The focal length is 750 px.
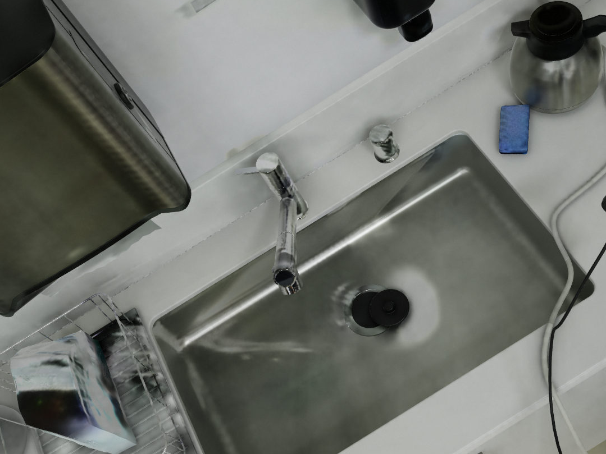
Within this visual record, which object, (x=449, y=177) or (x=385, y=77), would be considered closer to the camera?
(x=385, y=77)

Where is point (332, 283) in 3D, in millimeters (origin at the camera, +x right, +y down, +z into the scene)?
(62, 116, 1542)

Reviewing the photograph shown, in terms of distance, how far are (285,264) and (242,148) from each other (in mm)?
306

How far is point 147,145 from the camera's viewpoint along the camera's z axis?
101.4cm

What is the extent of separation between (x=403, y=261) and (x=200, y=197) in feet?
1.41

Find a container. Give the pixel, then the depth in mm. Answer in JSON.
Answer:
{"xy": [64, 374], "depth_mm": 1253}

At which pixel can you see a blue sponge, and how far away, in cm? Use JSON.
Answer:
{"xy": [509, 116], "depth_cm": 141.2}

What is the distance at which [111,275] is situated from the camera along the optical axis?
4.799 feet

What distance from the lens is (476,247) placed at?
1.49 m

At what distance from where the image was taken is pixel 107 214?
3.404 ft

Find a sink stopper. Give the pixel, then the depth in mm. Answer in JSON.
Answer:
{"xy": [397, 308], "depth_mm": 1462}

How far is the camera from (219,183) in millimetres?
1405

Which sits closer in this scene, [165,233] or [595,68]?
[595,68]

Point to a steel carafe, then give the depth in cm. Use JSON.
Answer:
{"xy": [548, 81], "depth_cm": 133.3}

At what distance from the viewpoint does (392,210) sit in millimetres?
1567

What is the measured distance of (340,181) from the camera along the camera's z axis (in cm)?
148.2

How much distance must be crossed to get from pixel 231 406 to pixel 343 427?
236 mm

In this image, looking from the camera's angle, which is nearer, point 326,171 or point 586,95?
point 586,95

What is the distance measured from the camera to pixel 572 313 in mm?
1229

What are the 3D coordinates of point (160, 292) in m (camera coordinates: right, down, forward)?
(-0.281, 0.129, 1.486)

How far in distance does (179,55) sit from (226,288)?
518mm
